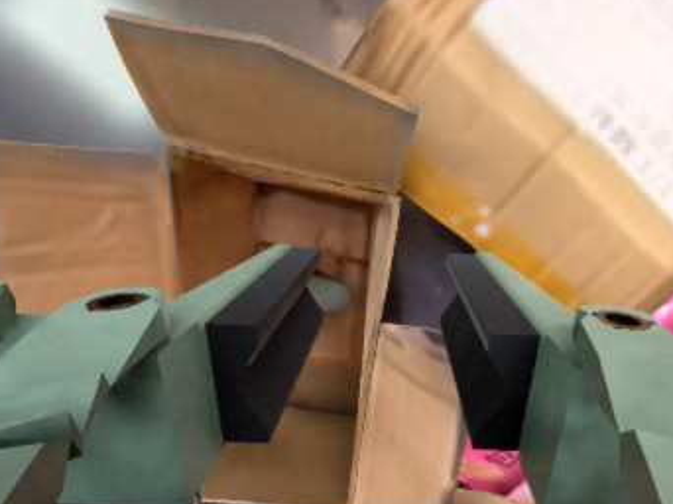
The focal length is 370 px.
What planar nudge makes the fingers point straight at the surface at 126,0 (centimetres)? Say it as you would aloud.
left sixteen centimetres, up twelve centimetres
left/right + up/down from the gripper axis to the surface at 95,60
Use centimetres. Say it as you would aloud.
left nineteen centimetres, up nine centimetres
Determine the lateral and vertical displacement of the end effector required to align it with the surface at 361,136 in the gripper's own frame. Use centimetres. Say it as you would aloud.
left one centimetre, up four centimetres
Tool tip moves 12 centimetres along its heading. Still short of the surface at 95,60 afterwards? Yes or no?
yes
camera to the surface at 361,136 distance pls
Use centimetres. Say it as you would aloud.
twelve centimetres
What's the approach distance from the fingertips to the surface at 126,0 (centimetres)? Say it as you would aloud.
eighteen centimetres
